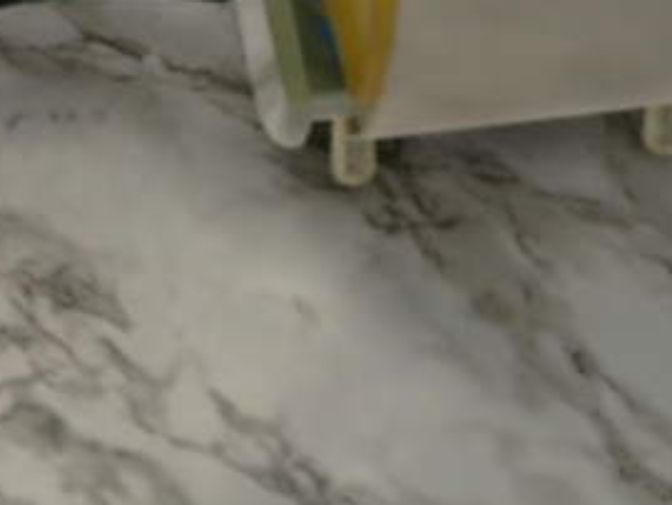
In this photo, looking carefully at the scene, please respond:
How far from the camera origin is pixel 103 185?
0.562 m

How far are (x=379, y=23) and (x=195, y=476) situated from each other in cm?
17.8

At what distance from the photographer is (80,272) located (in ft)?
1.775

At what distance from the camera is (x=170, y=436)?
50.9 centimetres

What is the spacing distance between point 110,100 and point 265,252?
9.8cm

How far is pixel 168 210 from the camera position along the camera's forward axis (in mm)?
559

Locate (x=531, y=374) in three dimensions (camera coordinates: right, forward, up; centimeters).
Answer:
(7.1, 53.4, -4.5)

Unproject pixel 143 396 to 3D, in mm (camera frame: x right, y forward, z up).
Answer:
(-71, 516, -53)

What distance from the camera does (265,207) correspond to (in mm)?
563

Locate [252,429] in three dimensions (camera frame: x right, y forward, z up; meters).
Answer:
(-0.031, 0.513, -0.064)

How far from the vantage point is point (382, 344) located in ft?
1.757

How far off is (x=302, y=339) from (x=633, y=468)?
126mm

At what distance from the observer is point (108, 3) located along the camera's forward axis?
2.008 ft

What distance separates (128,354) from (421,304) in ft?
0.374

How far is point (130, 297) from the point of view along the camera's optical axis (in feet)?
1.762

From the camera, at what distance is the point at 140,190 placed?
563 mm
